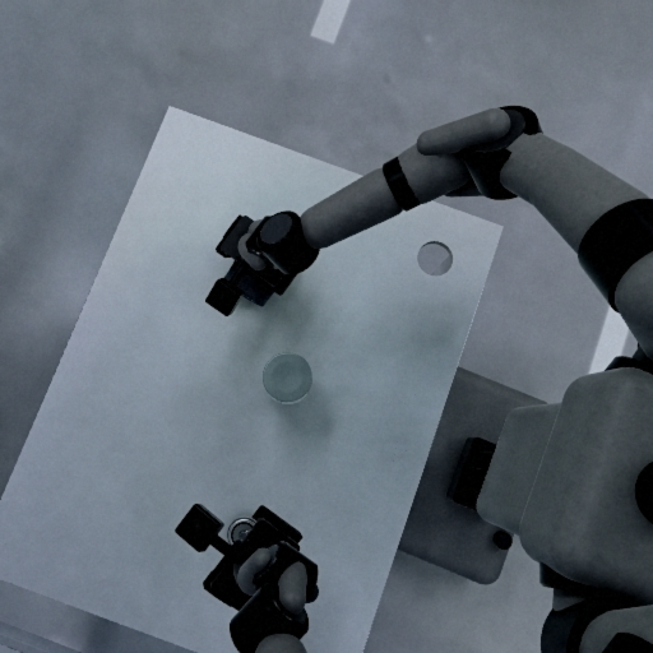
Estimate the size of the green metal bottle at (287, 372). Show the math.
Physical span ≈ 7.5 cm
Edges: (287, 352), (287, 404)
Span in pixels = 404 − 352 = 52 px
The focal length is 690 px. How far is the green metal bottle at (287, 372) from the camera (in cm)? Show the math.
Distance = focal length × physical span / span in pixels = 690 × 7.5 / 52 = 99.5 cm
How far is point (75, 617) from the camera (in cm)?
159.5
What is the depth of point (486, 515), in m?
0.93
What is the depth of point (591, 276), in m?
0.62
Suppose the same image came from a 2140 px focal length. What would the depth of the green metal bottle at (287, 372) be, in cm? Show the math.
Distance = focal length × physical span / span in pixels = 2140 × 7.5 / 52 = 308.7 cm
